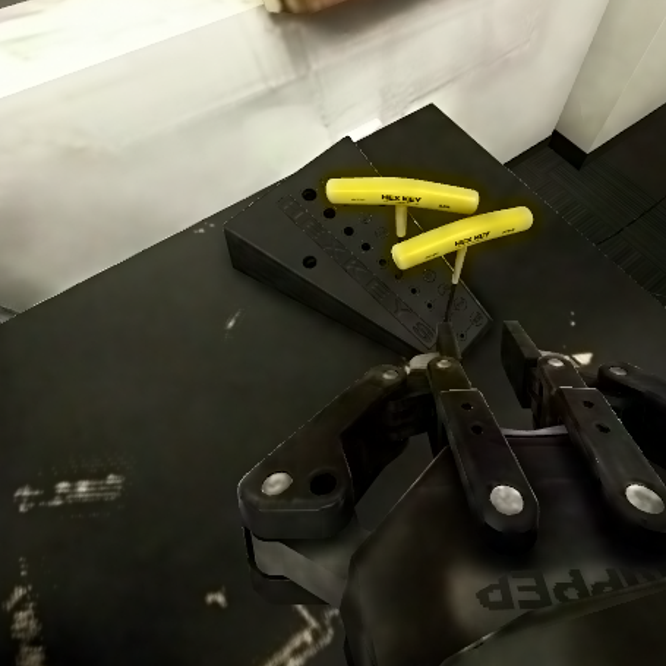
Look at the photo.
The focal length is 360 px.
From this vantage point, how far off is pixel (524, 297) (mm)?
258mm
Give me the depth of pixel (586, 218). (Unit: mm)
990mm
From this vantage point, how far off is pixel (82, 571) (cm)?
28.0cm
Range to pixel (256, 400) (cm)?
28.6cm
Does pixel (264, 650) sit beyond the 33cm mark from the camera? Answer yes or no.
No
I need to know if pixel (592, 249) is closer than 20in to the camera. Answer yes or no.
Yes
